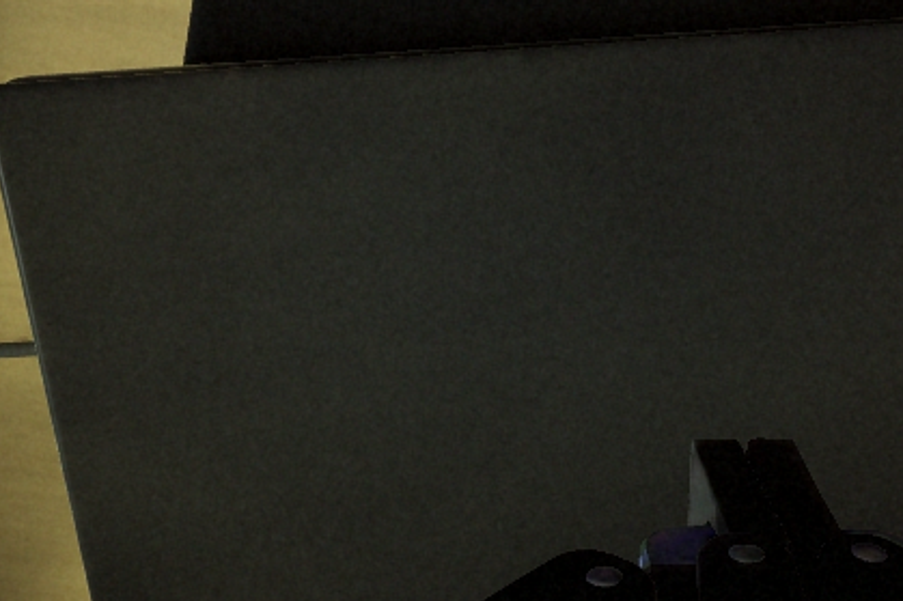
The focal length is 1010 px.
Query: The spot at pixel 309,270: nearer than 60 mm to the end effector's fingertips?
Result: nope
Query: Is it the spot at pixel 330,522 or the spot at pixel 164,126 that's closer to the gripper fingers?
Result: spot at pixel 330,522
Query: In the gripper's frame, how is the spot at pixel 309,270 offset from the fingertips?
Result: left by 81 mm, up by 28 mm, forward by 46 mm
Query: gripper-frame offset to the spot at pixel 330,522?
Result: left by 80 mm, down by 30 mm, forward by 48 mm
